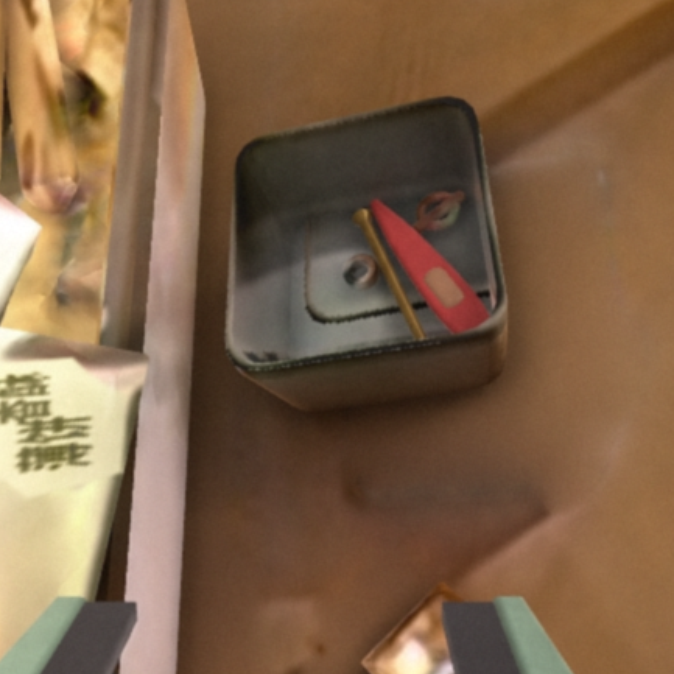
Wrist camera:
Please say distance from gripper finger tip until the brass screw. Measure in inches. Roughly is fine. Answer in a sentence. Distance from the claw tips to the brass screw is estimated at 7 in.
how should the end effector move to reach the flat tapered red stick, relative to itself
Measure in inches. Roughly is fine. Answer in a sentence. The displacement from the fingertips to the flat tapered red stick in the end-effector frame is 1 in right, 2 in up and 7 in forward.
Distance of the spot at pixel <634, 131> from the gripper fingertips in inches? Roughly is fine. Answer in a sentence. The spot at pixel <634, 131> lies roughly 10 in from the fingertips.
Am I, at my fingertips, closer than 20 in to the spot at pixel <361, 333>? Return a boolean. True
